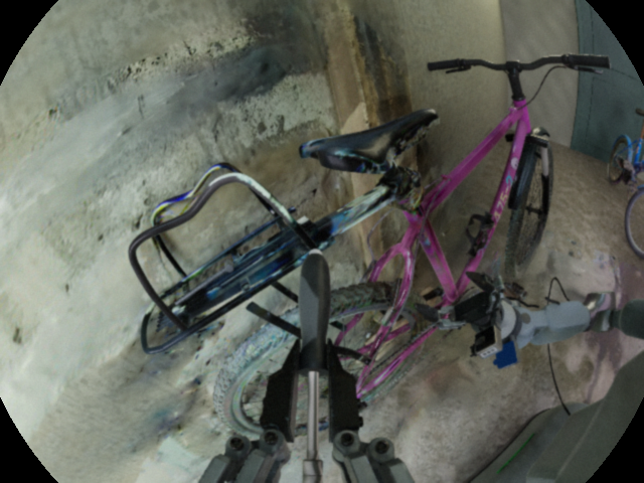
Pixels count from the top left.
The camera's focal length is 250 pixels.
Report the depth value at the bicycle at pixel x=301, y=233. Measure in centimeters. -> The bicycle at pixel x=301, y=233 sits about 26.3 centimeters away.
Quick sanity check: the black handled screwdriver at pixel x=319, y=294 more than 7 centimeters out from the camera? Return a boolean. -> True
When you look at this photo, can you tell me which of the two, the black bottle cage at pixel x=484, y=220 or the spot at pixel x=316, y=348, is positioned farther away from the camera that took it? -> That would be the black bottle cage at pixel x=484, y=220.
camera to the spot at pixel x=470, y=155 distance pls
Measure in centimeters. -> Its depth is about 46.0 centimeters.
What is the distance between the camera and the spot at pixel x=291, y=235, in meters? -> 0.345 meters from the camera.
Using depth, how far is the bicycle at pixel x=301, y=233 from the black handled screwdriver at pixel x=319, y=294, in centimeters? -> I'd say 12.1 centimeters.
